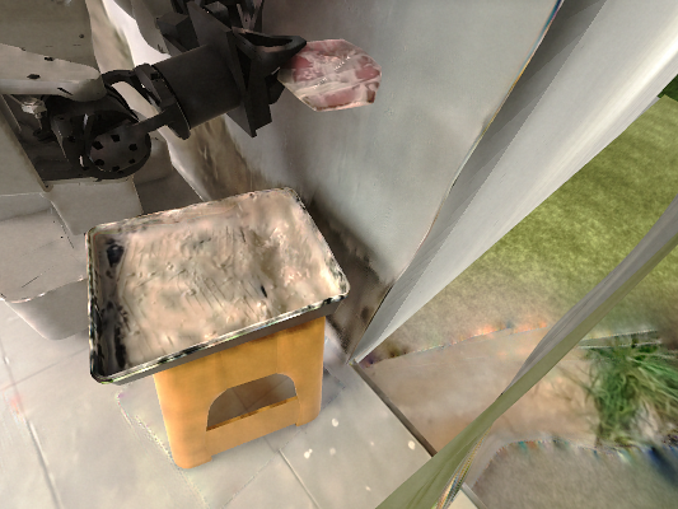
point-to-point distance the yellow plastic stool seen at (182, 396)–the marbled pink slab seen at (335, 85) - 49.7 cm.
larger camera distance the marbled pink slab seen at (335, 85) or the thin curved sheet seen at (457, 477) - The thin curved sheet.
larger camera distance point (449, 106) or the yellow plastic stool seen at (182, 396) - The yellow plastic stool seen at (182, 396).
more distant: point (387, 373) or the rectangular tray seen at (289, 321) - Point (387, 373).
point (113, 167) vs point (172, 143) closest - Point (113, 167).
range to point (523, 270) - 155.2 cm.
point (584, 0) camera depth - 32.7 cm.
point (593, 429) observed depth - 109.5 cm.
